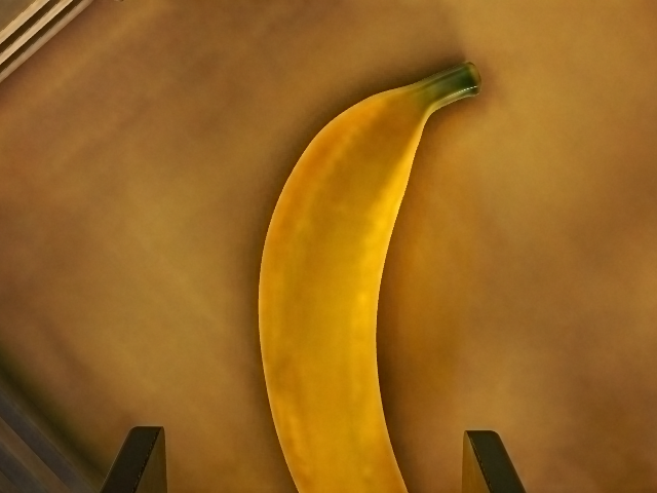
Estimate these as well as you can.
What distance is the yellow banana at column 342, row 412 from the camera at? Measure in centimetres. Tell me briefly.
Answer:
About 25.6 cm.
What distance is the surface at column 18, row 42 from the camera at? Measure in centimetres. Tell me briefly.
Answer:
About 24.1 cm.
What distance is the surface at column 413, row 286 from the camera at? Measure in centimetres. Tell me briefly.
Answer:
About 28.6 cm.
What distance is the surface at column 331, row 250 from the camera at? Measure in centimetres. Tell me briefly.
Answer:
About 24.4 cm.
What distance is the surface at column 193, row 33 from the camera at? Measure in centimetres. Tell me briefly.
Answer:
About 26.6 cm.
